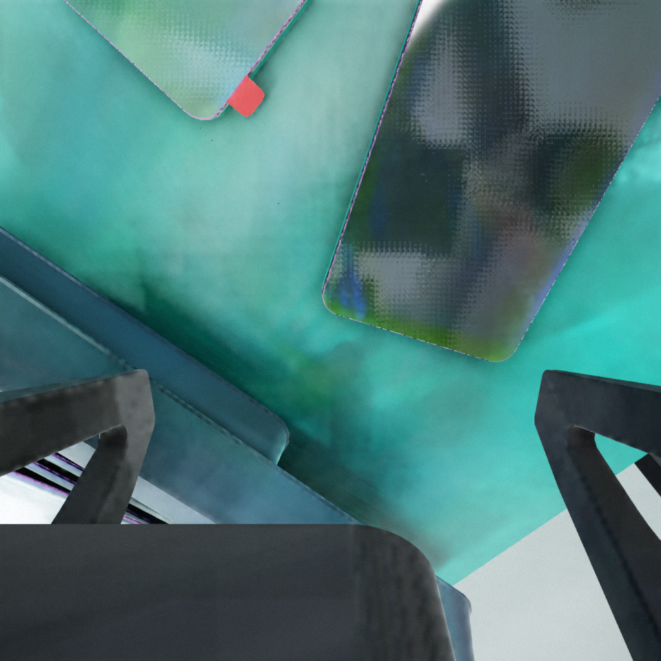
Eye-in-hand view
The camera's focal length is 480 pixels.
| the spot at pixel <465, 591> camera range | 1382 mm. |
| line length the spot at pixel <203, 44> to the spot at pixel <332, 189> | 57 mm. |
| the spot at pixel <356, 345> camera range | 191 mm. |
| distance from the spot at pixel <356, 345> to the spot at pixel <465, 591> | 1457 mm. |
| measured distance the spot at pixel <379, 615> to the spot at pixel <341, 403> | 181 mm. |
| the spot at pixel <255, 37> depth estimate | 137 mm. |
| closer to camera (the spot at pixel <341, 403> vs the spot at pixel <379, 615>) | The spot at pixel <379, 615>. |
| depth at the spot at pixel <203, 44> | 138 mm. |
